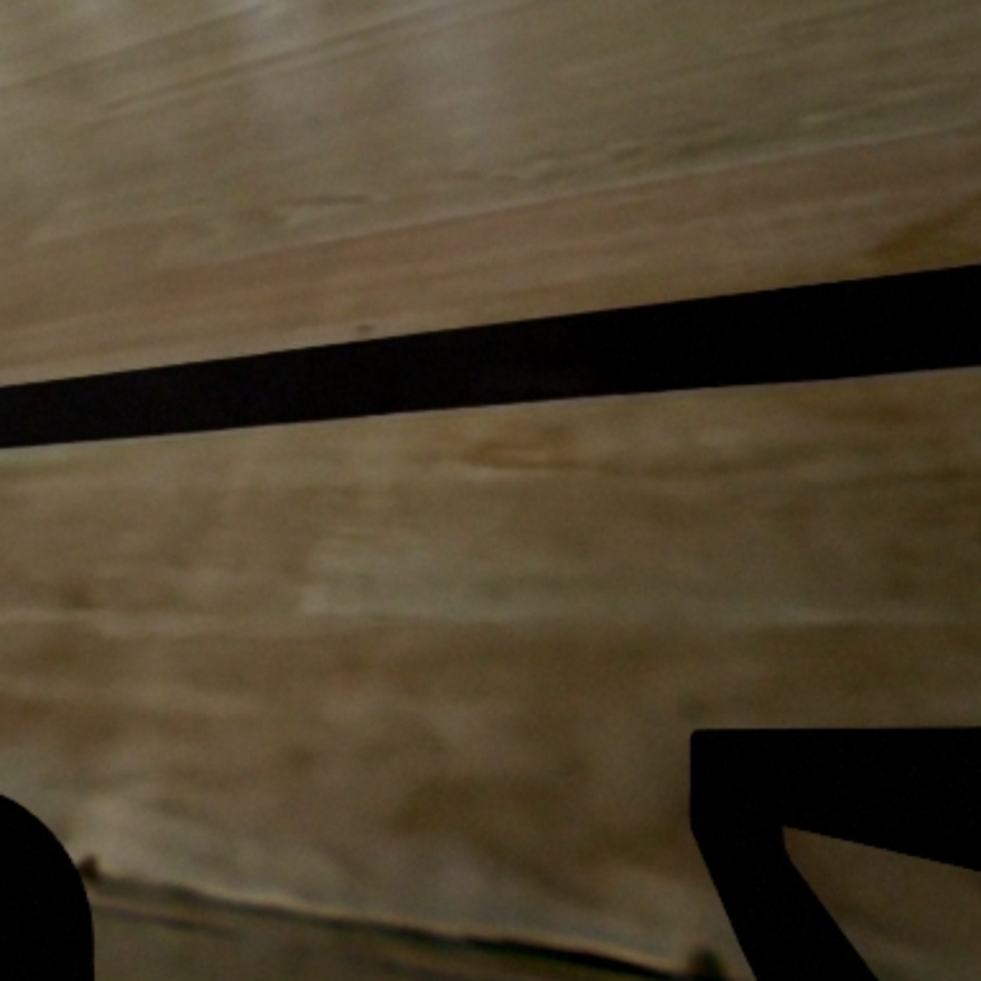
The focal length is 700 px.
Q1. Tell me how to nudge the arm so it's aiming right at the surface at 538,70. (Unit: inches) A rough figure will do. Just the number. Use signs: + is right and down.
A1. (3, -10)

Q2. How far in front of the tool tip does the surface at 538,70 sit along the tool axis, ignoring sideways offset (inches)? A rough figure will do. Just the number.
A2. 11

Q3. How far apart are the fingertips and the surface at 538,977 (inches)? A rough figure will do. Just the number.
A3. 2

